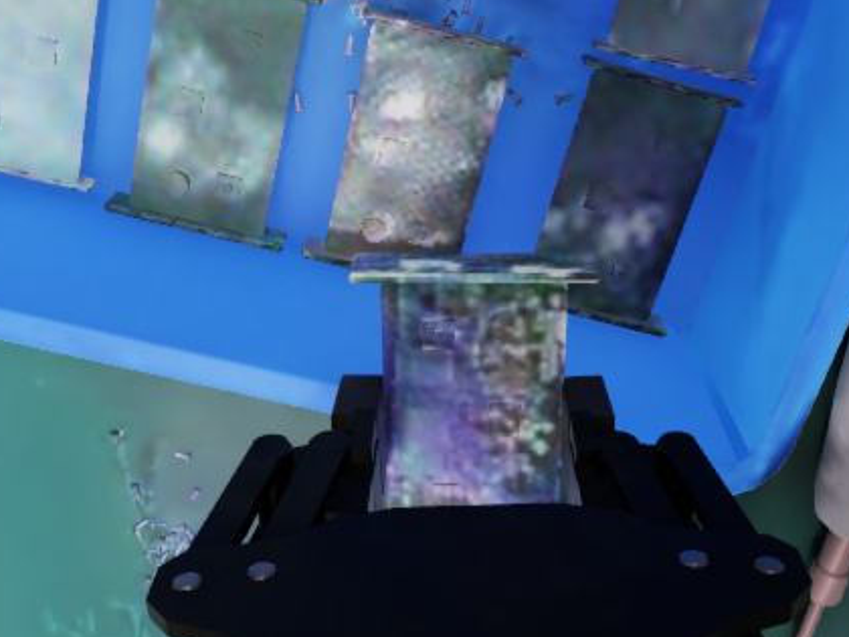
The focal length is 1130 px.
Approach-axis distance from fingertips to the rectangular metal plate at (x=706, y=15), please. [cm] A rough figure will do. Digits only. 7
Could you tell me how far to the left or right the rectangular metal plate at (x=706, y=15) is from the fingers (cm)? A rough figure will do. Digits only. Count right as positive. 6
